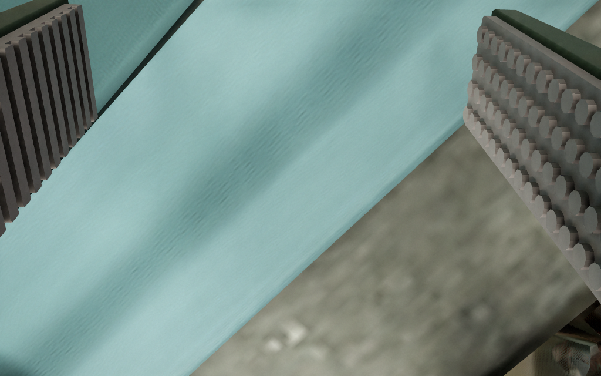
> What left-right shift would put the TCP in line with the point at (307, 136)? Report lengths in cm. Leave out the unit. Positive means left.
-0.7
> How far do the fingertips need to slide left or right to match up with the point at (159, 103)? Report lengths in cm. Leave out the unit. Positive means left.
+3.8
> how far sideways is the point at (360, 178) from the tool tip
Report lengths in cm. Leave out the unit. Use signs: + is left.
-2.6
